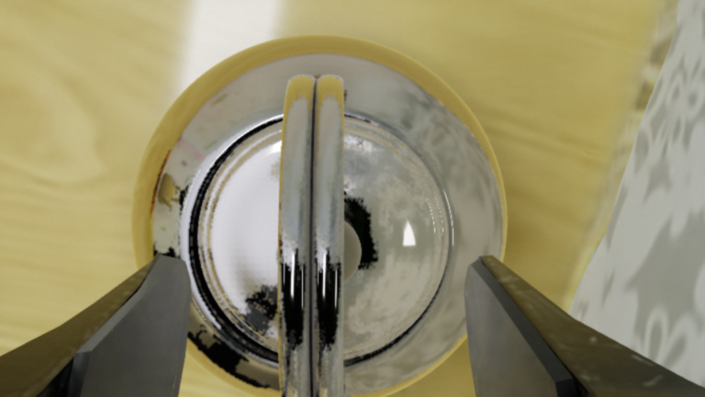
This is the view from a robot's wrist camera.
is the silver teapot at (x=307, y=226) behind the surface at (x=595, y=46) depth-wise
No.

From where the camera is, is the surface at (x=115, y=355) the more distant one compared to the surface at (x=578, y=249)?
No.

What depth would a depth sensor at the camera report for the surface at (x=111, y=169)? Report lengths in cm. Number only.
31.2

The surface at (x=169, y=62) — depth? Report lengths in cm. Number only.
30.7

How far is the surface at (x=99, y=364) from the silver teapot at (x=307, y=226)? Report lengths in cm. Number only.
7.2

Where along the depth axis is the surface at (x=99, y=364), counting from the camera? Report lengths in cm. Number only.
9.5

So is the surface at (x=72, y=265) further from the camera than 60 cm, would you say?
No.

